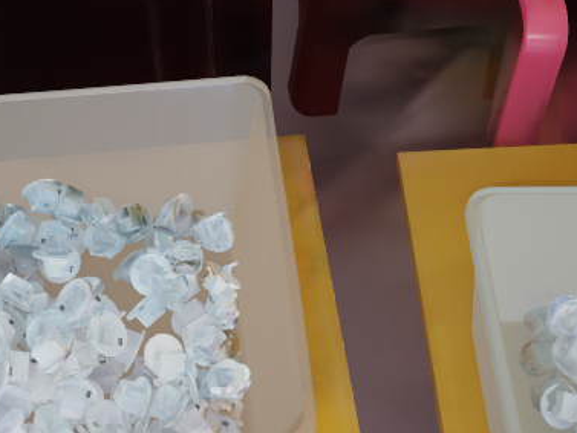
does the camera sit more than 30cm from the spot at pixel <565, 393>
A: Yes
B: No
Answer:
A
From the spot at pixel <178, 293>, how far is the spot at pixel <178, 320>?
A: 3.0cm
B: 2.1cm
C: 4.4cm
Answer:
C
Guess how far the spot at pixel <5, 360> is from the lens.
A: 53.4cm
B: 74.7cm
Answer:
B
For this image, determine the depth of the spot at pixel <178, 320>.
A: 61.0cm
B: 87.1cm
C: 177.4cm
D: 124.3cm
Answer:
B
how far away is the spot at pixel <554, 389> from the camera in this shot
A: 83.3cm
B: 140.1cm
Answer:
A
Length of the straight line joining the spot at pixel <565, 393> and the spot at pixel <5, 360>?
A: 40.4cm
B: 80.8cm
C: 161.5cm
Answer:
A
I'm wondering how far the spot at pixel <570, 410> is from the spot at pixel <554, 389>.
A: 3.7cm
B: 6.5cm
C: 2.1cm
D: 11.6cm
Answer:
C
